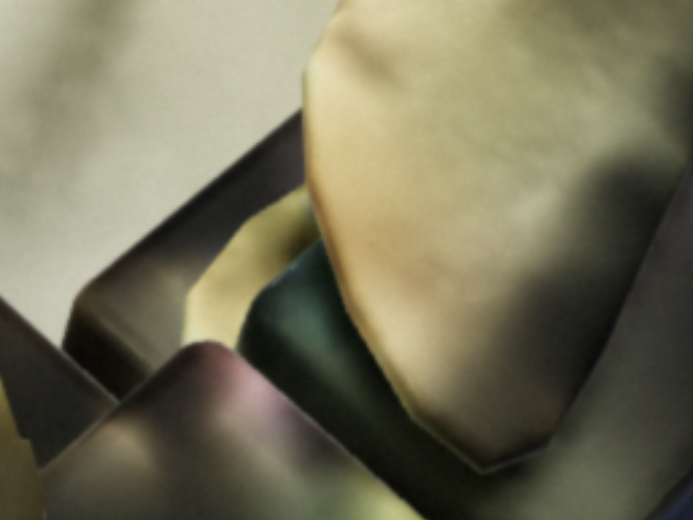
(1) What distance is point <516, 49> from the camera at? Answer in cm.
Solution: 26.0 cm.
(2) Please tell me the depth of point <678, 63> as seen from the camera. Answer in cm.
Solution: 26.5 cm.
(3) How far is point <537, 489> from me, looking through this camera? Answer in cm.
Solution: 24.3 cm.
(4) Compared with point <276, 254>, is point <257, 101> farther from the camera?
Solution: Yes.
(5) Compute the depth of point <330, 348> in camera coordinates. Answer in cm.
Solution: 24.6 cm.
